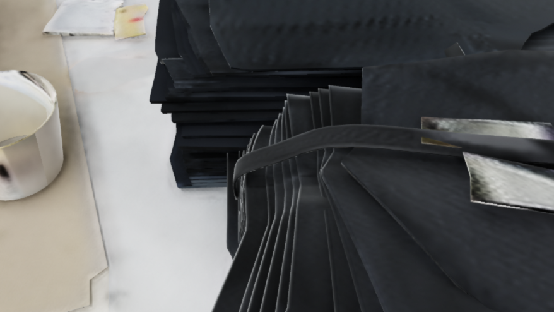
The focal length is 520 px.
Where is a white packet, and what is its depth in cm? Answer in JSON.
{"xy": [101, 11], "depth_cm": 76.9}
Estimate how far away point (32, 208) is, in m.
0.52
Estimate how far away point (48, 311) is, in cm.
43.8
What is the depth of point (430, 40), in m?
0.45
